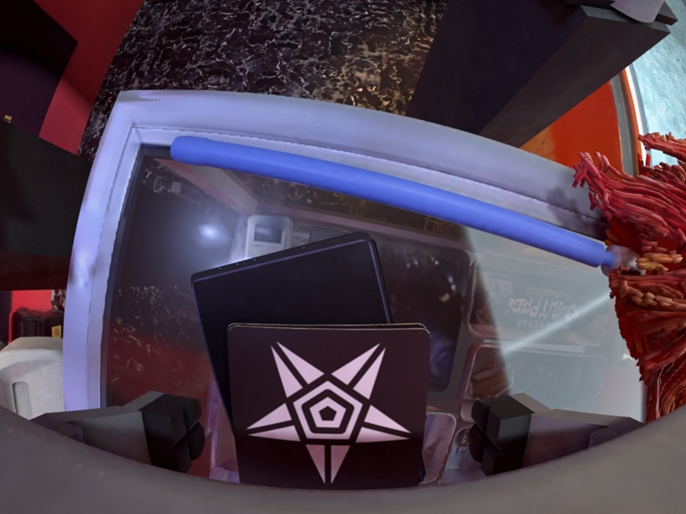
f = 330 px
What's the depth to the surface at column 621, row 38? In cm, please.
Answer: approximately 15.1 centimetres
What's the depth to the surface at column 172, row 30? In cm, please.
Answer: approximately 117.0 centimetres
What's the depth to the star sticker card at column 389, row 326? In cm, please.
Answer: approximately 10.2 centimetres
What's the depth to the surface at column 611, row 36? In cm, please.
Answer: approximately 14.8 centimetres
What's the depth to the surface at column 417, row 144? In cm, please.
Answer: approximately 11.7 centimetres
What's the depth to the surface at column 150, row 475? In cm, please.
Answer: approximately 2.7 centimetres
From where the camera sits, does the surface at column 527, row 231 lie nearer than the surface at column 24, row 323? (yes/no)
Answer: yes
